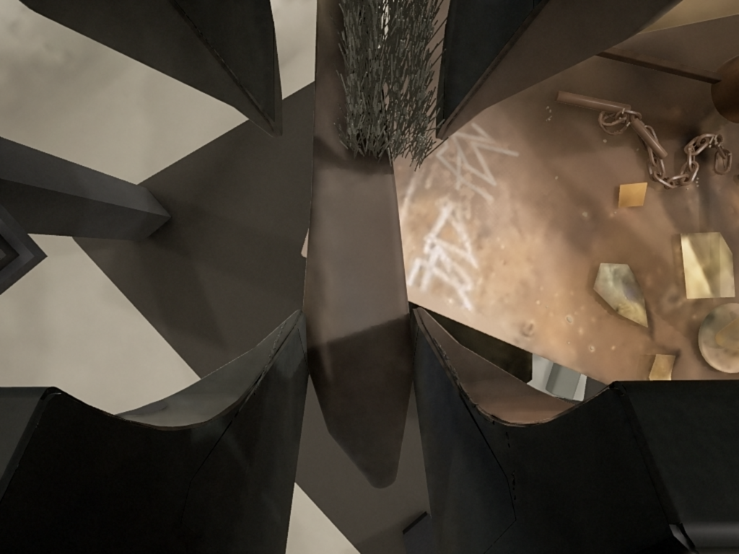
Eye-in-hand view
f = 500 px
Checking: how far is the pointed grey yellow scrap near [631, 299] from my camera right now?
Approximately 29.4 cm.
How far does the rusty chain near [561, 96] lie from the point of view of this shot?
Approximately 28.1 cm.
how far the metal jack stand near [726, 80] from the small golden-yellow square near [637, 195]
Approximately 7.1 cm.
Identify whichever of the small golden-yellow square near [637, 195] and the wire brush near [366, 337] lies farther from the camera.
The small golden-yellow square.
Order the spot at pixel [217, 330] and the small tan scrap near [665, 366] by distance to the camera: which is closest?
The small tan scrap near [665, 366].
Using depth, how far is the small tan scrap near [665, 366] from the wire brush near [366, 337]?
Approximately 22.9 cm.
